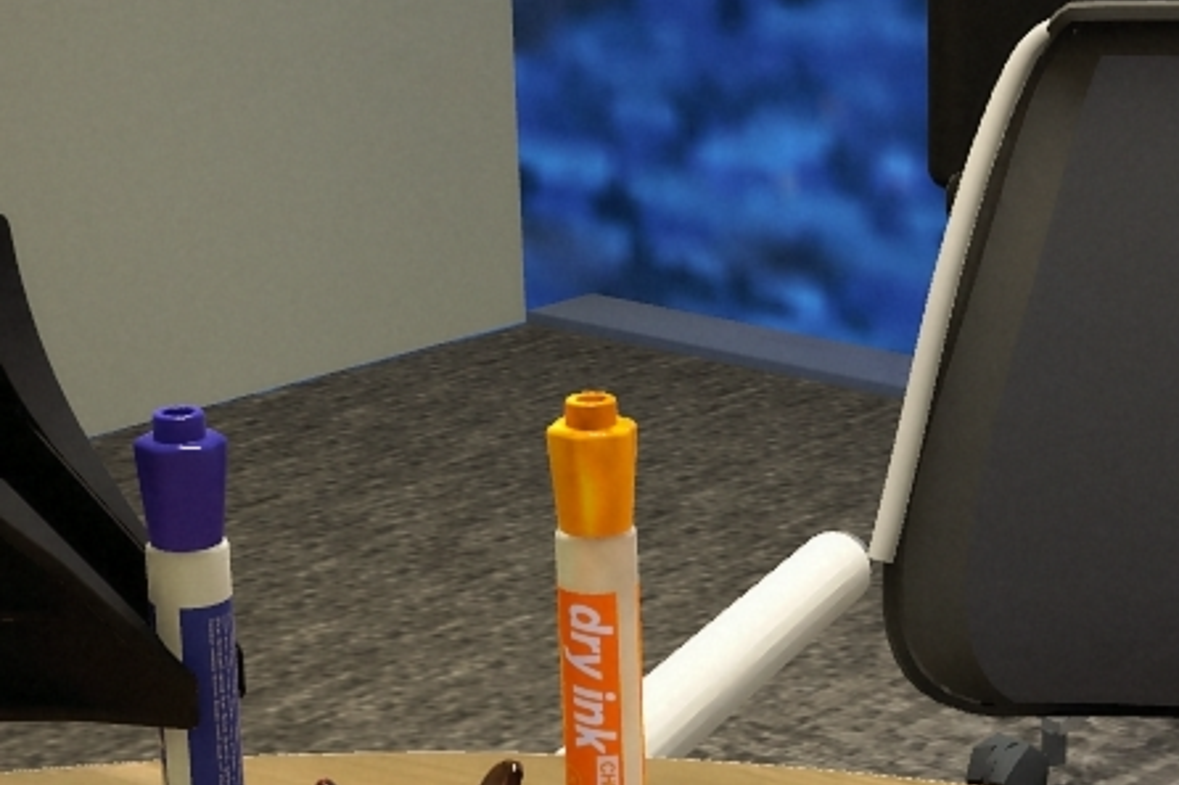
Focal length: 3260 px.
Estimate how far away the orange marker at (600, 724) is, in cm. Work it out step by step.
Real size ≈ 1.7 cm
Opposite edges: (563, 726), (641, 723)
Size in the image = √((641 − 563)² + (726 − 723)²) = 78 px
Depth = focal length × real size ÷ size in the image = 3260 × 1.7 ÷ 78 = 71.1 cm
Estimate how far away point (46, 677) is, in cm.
70.7
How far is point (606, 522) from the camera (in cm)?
69.7
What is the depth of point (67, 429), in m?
0.725
